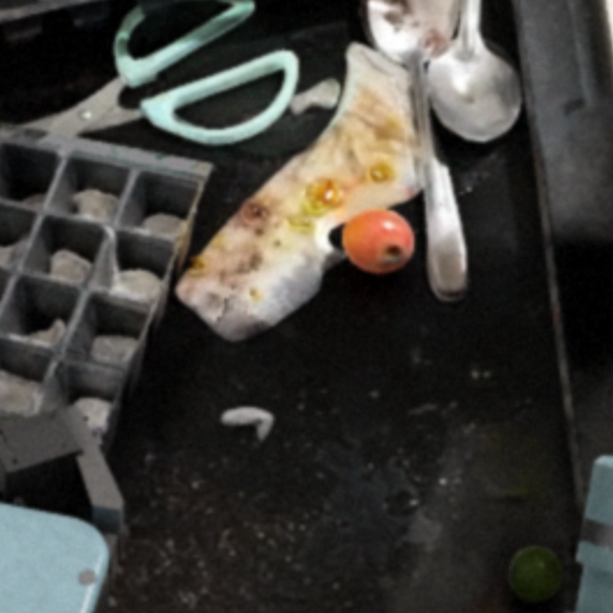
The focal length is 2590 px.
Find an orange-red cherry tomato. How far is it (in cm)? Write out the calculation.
Location: (364, 237)
Endpoints: (342, 240), (414, 240)
Apparent span = 414 - 342 = 72 px
Real span: about 2.6 cm
Depth = focal length * real span / apparent span = 2590 * 2.6 / 72 = 93.5 cm
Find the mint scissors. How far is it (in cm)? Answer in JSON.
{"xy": [107, 107], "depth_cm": 100.6}
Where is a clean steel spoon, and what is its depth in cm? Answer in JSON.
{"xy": [484, 79], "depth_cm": 101.7}
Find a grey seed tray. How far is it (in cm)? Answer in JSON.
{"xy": [160, 183], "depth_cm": 94.7}
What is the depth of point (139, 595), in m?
0.890
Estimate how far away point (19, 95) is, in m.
1.014
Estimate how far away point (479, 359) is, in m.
0.947
